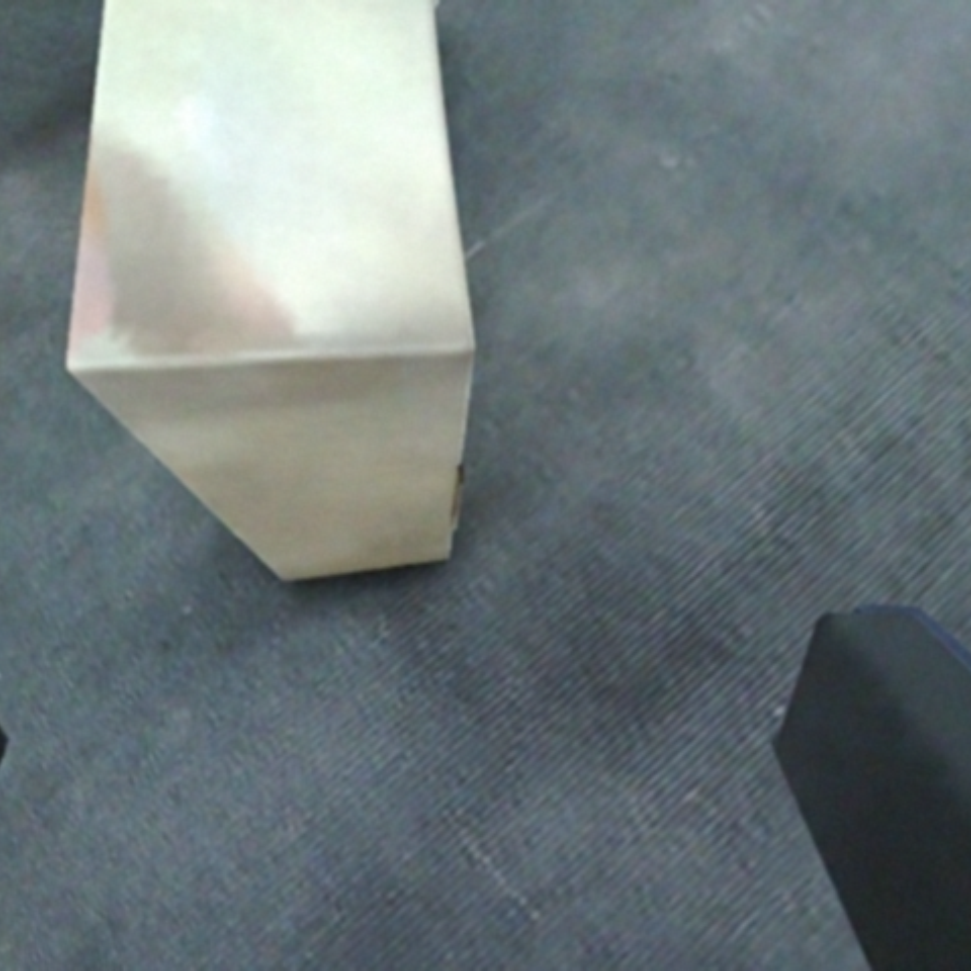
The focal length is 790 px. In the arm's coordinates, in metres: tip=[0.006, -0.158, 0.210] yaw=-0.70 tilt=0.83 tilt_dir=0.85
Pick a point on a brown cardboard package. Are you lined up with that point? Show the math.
Brown cardboard package: at (255, 352)
Where the gripper would land if lowered straight down: (385, 712)
Offset right in the picture ~ -0.018 m
Offset up in the picture ~ 0.043 m
Picture right, in the arm's axes = (cos(yaw), sin(yaw)) = (cos(-0.70), sin(-0.70)) = (0.765, -0.644)
Picture up, in the arm's axes = (-sin(yaw), cos(yaw)) = (0.644, 0.765)
Move = offset right * picture right + offset up * picture up = -0.018 * (0.765, -0.644) + 0.043 * (0.644, 0.765) = (0.014, 0.044) m
Goal = tip + move = (0.006, -0.158) + (0.014, 0.044) = (0.020, -0.114) m
Distance to move = sqrt(0.014**2 + 0.044**2) = 0.046 m
Lined up (within 0.02 m)? 0.046 >= 0.02, so no
